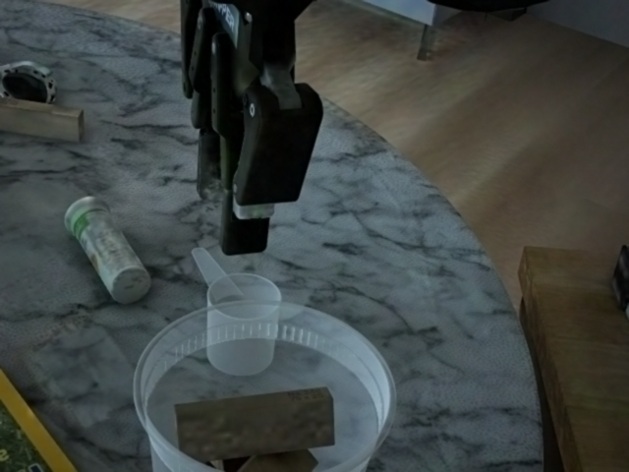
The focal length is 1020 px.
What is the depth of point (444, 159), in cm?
239.9
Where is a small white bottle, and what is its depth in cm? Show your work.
Position in the image: (100, 247)
Opposite edges: (95, 268), (130, 246)
Size in pixels = sqrt((130 - 95)**2 + (268 - 246)**2) = 41 px
True size ~ 2.8 cm
Distance = focal length * true size / size in pixels = 1020 * 2.8 / 41 = 69.7 cm
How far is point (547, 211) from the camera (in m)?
2.257
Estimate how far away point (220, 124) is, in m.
0.435
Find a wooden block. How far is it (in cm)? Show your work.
Position in the image: (35, 112)
Opposite edges: (39, 136), (44, 103)
Size in pixels = sqrt((44 - 39)**2 + (136 - 103)**2) = 33 px
True size ~ 2.8 cm
Distance = focal length * true size / size in pixels = 1020 * 2.8 / 33 = 86.5 cm
